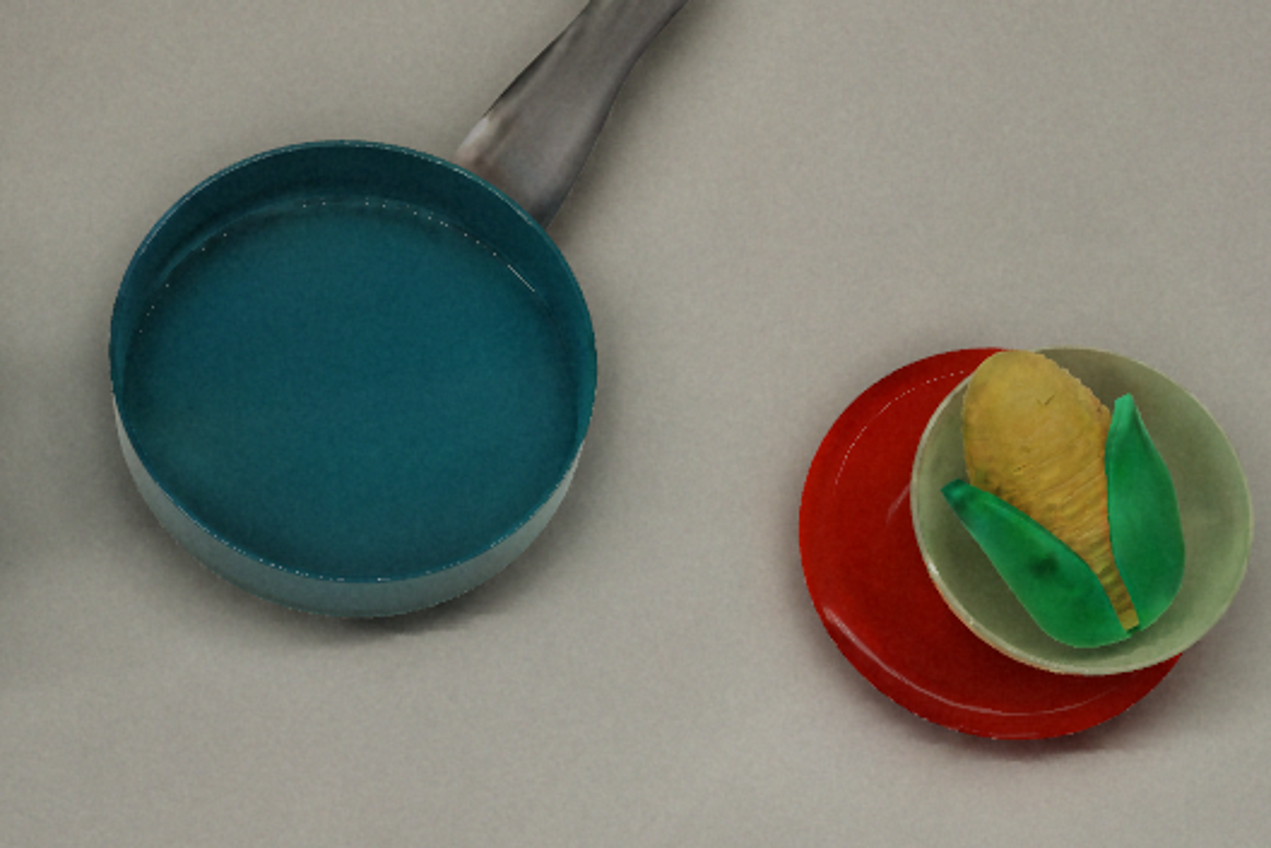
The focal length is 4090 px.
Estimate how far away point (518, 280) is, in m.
0.99
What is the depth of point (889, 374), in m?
0.99
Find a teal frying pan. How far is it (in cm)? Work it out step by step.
Position in the image: (282, 336)
Opposite edges: (152, 227), (591, 328)
Apparent size = √((591 − 152)² + (328 − 227)²) = 450 px
True size ≈ 10.6 cm
Depth = focal length × true size ÷ apparent size = 4090 × 10.6 ÷ 450 = 96.3 cm
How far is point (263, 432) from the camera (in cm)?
97.0
